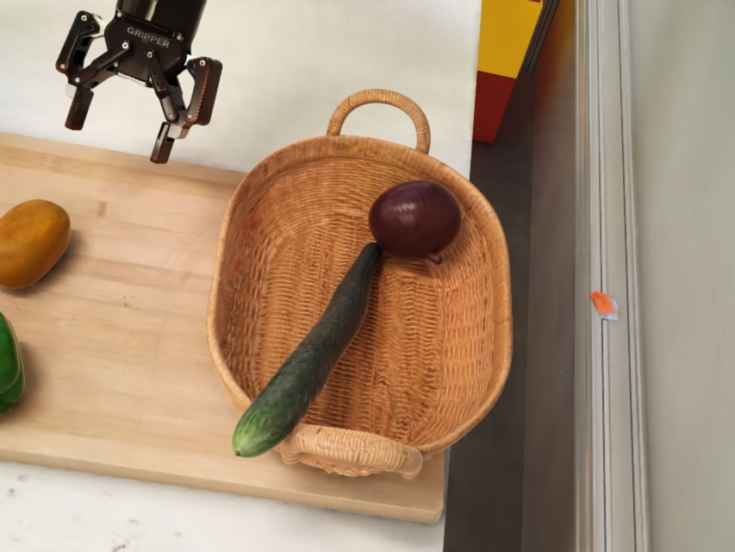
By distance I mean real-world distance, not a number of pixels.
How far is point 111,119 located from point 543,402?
0.755 metres

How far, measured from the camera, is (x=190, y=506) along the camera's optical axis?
1.117m

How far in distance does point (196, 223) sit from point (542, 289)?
2.675 ft

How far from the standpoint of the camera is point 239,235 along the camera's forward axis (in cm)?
123.7

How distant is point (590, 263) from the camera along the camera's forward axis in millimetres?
1440

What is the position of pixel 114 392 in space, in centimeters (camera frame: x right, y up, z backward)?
(-22.2, -10.1, -114.9)

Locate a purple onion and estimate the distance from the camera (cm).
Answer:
[423,212], 123.1 cm

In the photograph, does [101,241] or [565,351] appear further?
[565,351]

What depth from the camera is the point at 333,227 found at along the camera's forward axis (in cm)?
130.5

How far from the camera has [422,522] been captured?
3.773 ft

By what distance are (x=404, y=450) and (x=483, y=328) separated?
226mm

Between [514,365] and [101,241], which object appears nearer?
[101,241]

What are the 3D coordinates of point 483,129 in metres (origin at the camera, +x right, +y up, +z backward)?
(0.198, 0.249, -2.247)

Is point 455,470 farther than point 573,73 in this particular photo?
No

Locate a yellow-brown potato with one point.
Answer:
(21, 241)

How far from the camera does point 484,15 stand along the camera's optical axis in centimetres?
206.4

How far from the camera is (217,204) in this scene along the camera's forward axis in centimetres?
130.9

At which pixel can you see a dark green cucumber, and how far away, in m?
(333, 335), 1.133 m

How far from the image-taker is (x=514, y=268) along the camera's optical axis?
6.888 ft

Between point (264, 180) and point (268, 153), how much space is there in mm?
146
